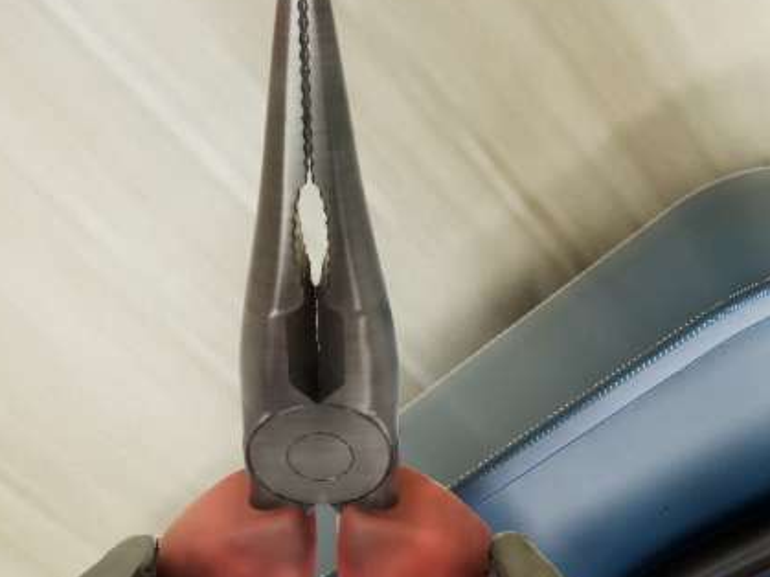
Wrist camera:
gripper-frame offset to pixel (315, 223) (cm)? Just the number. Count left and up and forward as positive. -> (+0.8, +0.2, +10.9)
